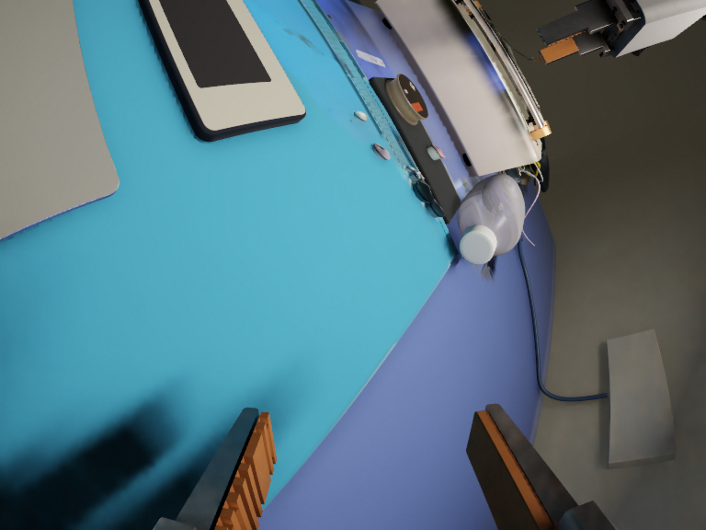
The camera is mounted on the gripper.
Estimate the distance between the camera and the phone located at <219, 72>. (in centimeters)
The phone located at <219, 72> sits about 13.3 centimetres away.

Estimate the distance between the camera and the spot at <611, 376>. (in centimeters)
The spot at <611, 376> sits about 35.6 centimetres away.

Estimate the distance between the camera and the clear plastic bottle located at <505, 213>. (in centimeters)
The clear plastic bottle located at <505, 213> sits about 26.6 centimetres away.

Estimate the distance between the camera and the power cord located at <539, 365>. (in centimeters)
The power cord located at <539, 365> sits about 41.9 centimetres away.

